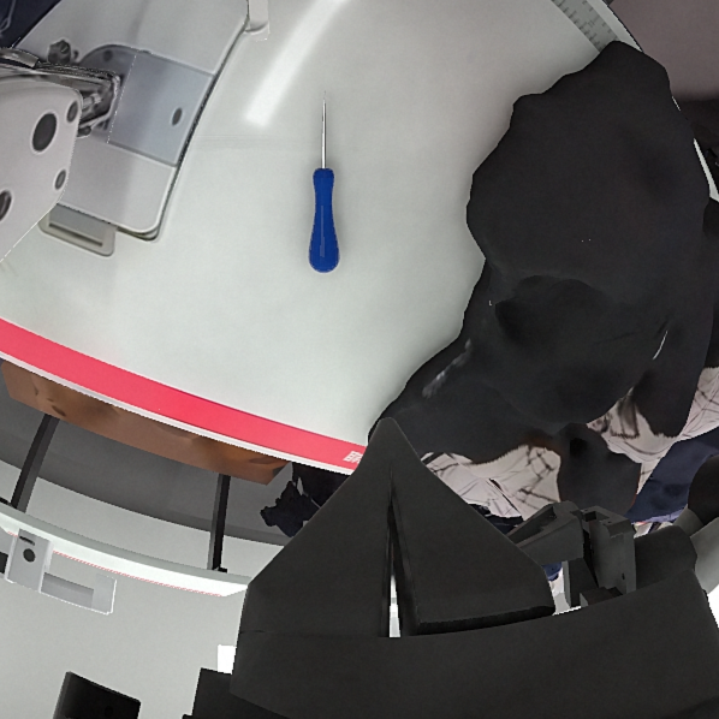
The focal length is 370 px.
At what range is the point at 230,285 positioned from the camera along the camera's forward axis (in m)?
0.26

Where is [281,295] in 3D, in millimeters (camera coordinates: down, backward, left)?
(-49, -274, 59)

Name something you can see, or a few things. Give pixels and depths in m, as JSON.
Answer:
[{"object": "garment", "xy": [588, 220], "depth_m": 0.153}, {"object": "blue handled awl", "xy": [324, 249], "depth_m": 0.226}]

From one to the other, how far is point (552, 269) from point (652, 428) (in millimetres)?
149

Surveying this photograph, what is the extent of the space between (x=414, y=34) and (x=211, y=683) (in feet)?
0.91

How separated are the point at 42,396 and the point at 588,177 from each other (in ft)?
4.05

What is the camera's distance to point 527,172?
163 mm

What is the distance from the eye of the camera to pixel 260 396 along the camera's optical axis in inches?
14.18

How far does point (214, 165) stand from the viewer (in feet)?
0.65

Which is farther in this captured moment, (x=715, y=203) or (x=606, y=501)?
(x=606, y=501)

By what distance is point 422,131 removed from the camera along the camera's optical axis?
0.624 feet

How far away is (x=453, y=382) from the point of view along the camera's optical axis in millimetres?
268

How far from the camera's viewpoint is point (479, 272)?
0.27 m

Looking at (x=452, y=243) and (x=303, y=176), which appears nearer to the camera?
(x=303, y=176)

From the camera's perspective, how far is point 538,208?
6.46 inches

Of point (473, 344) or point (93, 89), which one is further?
point (473, 344)

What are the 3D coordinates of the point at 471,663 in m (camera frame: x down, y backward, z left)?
(0.037, -0.033, -0.013)

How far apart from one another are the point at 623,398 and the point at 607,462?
0.09m
